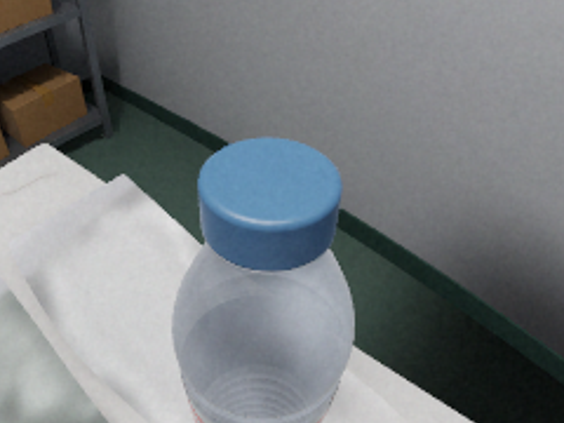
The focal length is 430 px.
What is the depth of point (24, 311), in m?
0.328
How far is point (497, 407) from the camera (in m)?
0.971
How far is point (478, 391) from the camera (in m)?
1.010
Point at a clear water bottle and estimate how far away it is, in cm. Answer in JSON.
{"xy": [259, 400], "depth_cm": 10.7}
